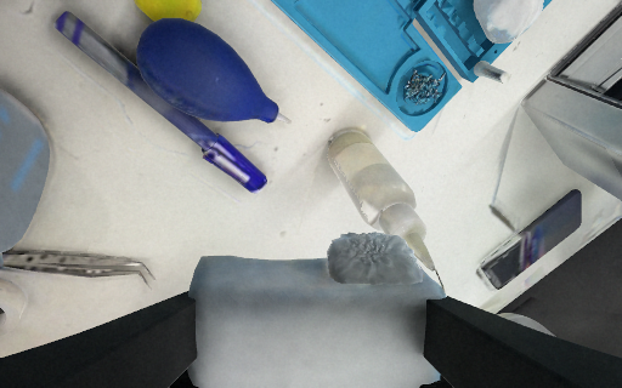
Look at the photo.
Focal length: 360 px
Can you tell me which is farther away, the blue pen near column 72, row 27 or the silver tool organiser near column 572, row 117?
the silver tool organiser

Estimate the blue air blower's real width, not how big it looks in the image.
1.5 in

